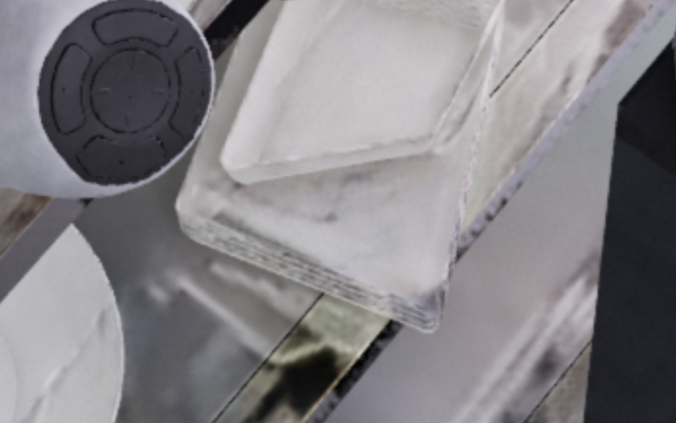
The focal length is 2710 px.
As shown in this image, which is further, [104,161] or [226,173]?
[226,173]

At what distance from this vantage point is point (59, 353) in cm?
173.1

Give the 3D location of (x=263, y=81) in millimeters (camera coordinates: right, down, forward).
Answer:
(-47, -82, 1702)

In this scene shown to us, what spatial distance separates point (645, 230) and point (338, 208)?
26.4cm

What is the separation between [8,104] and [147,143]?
0.053 metres

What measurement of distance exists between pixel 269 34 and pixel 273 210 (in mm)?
124

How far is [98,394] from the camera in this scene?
169.8 cm

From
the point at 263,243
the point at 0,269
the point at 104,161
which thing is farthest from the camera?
the point at 263,243

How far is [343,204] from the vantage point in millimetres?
1720

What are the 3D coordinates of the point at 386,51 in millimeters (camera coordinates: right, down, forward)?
(32, -103, 1750)

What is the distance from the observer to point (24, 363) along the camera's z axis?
1.738 metres

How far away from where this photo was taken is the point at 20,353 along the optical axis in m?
1.741

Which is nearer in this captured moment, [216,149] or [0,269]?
[0,269]

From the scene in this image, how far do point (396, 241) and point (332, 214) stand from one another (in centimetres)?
4.5

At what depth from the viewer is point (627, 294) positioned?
1.624m

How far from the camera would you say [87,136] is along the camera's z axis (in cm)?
98.8

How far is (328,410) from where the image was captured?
1.761 metres
